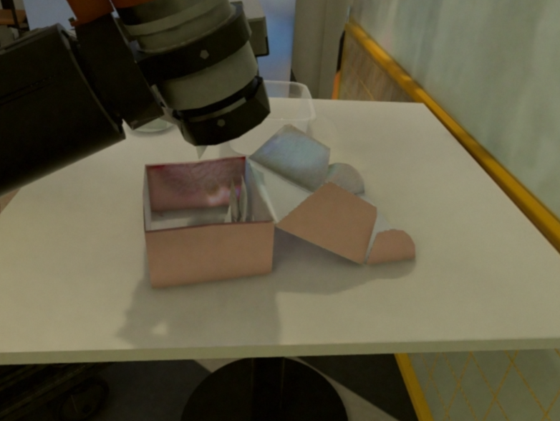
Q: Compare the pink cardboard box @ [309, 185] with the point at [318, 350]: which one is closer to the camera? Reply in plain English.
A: The point at [318, 350] is in front.
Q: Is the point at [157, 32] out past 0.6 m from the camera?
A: No.
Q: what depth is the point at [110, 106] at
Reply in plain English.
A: Somewhere near 0.295 m.
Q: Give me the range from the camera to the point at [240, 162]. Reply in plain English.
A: 0.695 m.
